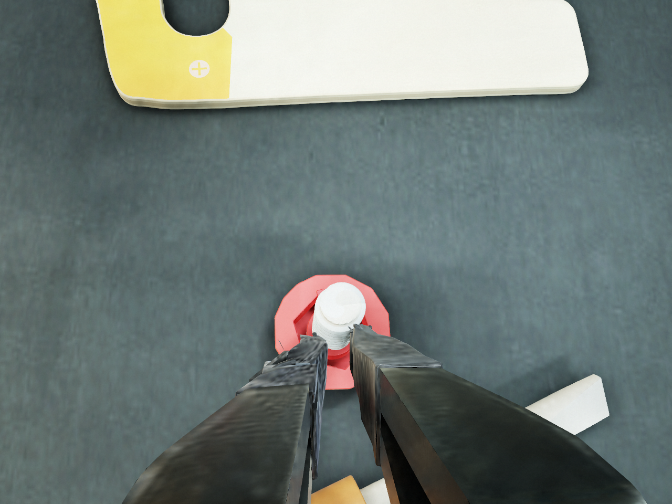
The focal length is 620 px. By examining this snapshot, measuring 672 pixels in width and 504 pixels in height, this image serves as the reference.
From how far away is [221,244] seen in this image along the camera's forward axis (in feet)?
0.647

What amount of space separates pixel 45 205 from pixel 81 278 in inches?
1.09

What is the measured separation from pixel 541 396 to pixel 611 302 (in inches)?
1.54

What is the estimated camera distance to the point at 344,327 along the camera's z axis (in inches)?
5.71

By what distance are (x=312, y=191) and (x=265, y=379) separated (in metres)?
0.100

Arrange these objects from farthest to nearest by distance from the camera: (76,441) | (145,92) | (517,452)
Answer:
1. (145,92)
2. (76,441)
3. (517,452)

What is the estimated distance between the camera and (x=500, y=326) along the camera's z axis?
19.5 centimetres

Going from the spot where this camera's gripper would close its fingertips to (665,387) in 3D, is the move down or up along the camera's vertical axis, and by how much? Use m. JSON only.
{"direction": "down", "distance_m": 0.019}

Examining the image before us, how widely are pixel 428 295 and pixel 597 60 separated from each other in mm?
110

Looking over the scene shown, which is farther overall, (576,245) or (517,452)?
(576,245)

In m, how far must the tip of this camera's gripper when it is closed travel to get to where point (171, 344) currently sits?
0.066

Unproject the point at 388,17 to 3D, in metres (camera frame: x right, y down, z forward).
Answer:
(0.019, -0.082, 0.218)

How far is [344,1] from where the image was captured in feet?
0.719

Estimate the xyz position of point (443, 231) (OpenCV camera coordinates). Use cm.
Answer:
(3.5, -0.7, 20.3)

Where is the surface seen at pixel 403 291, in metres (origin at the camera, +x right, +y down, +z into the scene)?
(0.021, 0.013, 0.196)

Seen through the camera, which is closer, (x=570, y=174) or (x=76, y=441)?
(x=76, y=441)

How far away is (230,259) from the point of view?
19.6 centimetres

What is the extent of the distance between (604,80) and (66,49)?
190 millimetres

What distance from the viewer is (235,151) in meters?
0.207

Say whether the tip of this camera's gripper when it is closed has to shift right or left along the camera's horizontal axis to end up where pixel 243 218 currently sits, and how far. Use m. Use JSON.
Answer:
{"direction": "left", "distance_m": 0.030}

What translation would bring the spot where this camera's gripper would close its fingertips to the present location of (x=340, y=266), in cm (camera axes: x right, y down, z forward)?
(0.2, -1.8, 5.3)

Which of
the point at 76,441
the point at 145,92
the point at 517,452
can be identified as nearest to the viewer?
the point at 517,452

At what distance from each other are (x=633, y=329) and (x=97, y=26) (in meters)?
0.207

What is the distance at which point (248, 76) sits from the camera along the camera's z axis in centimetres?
20.8

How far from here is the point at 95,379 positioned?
18.3 centimetres

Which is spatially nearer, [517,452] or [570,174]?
[517,452]

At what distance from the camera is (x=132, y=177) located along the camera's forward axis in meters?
0.202
